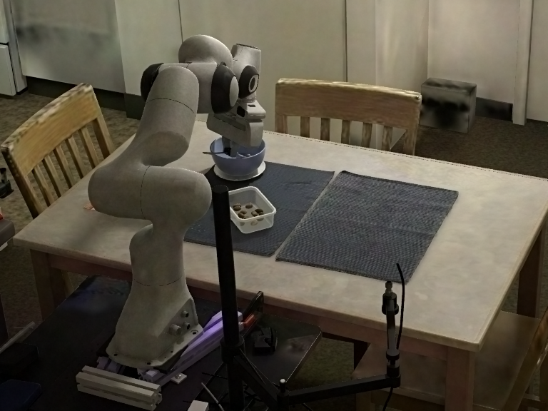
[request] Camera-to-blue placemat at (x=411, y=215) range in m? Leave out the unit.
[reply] 3.03
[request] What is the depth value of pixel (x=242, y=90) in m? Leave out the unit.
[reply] 3.02
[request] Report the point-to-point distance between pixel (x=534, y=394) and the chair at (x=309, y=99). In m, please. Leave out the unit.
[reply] 1.10
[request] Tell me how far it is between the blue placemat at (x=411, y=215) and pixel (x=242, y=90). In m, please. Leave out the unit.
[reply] 0.53
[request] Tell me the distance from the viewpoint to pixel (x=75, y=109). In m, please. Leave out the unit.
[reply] 3.42
